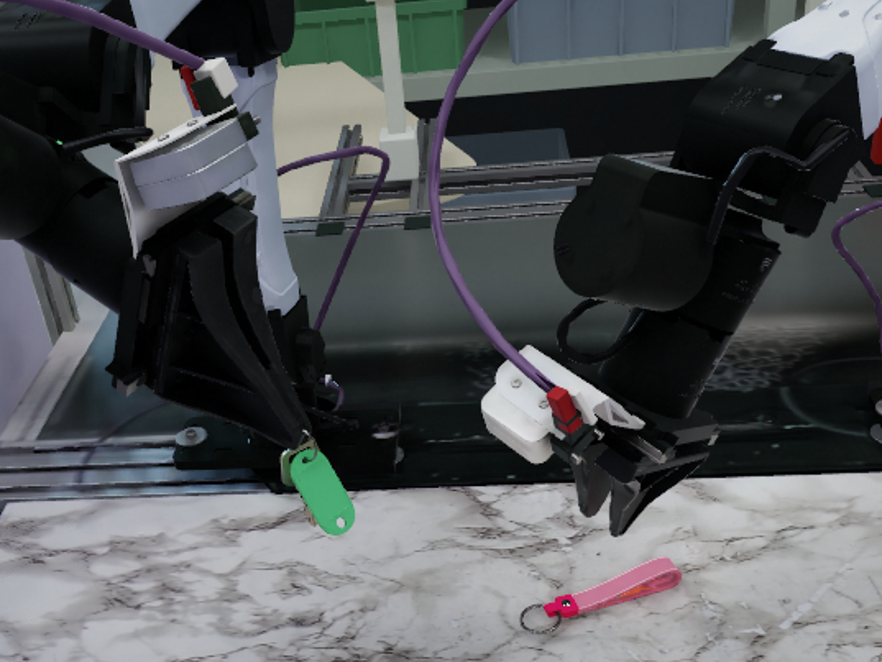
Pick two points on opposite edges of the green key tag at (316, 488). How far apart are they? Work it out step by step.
Real size ≈ 5.2 cm
Edges: (292, 450), (344, 532)
Size in the image = √((344 - 292)² + (532 - 450)²) = 97 px
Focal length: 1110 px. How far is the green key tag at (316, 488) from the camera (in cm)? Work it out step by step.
Depth = focal length · real size / size in the image = 1110 · 5.2 / 97 = 59.5 cm
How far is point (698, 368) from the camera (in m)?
0.61
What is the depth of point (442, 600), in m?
0.84
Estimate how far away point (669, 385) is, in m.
0.61
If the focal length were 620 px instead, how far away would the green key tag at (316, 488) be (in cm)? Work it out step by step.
Depth = focal length · real size / size in the image = 620 · 5.2 / 97 = 33.2 cm
